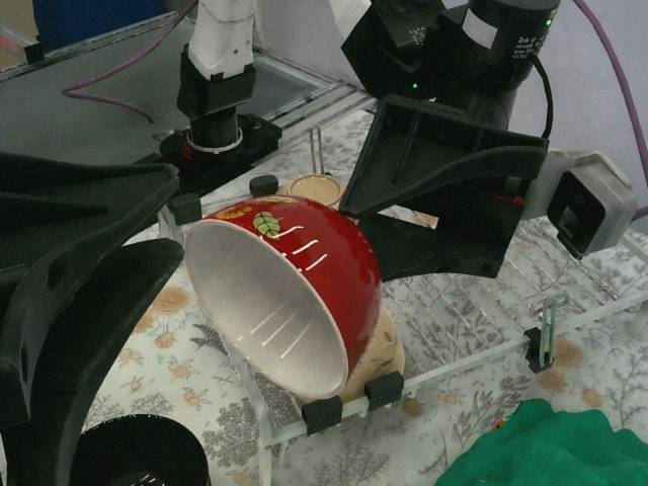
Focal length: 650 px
Operator: will need to grip the red bowl @ (310,320), how wide is it
Robot: roughly 10.1 centimetres
Operator: Between the red bowl @ (310,320) and the silver wire dish rack @ (332,409), what's the distance?
Robot: About 12.8 centimetres apart.
Operator: Work out how far the silver wire dish rack @ (332,409) is from the camera's viewpoint.
Robot: I'd say 49.4 centimetres.
